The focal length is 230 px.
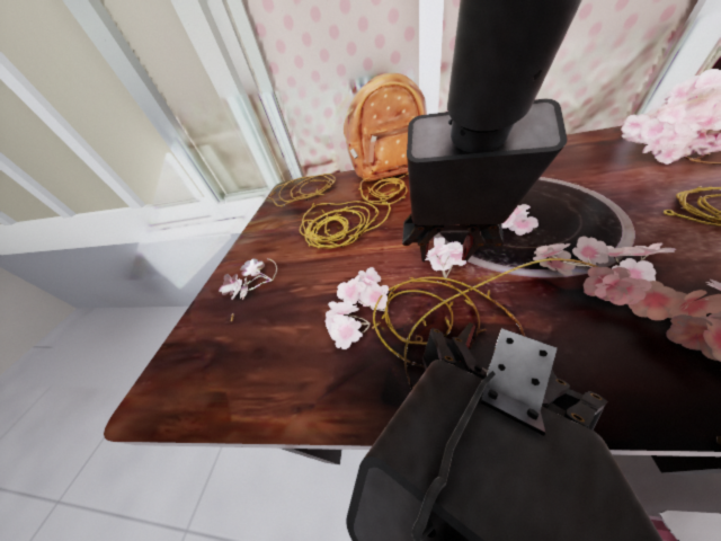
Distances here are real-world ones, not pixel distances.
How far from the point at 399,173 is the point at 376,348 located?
480 mm

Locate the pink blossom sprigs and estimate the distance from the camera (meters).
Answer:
[452,253], 0.344 meters

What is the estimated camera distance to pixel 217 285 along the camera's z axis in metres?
0.43

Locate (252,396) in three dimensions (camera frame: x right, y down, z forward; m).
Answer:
(-0.131, 0.153, 0.275)

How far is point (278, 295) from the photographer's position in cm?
38.5

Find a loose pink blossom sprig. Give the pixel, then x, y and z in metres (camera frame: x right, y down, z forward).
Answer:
(250, 265), at (-0.198, -0.009, 0.407)

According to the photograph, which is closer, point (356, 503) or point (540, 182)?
point (356, 503)

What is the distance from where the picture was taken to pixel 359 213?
52.0 centimetres

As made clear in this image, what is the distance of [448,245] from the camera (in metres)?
0.35

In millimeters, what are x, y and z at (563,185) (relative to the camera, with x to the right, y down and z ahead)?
(409, -171, 454)

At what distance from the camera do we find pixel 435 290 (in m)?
0.34

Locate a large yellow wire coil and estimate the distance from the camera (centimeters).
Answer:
(329, 219), 50.0 centimeters

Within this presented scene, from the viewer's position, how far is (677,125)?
0.42 meters

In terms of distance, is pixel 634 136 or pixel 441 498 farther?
pixel 634 136

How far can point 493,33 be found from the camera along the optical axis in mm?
91

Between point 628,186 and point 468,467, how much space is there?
1.999ft

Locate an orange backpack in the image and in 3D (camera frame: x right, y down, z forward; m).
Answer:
(383, 133), at (0.055, -0.326, 0.539)

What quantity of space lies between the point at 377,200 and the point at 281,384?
43.5 centimetres

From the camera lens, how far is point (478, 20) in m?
0.09

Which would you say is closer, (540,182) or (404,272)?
(404,272)
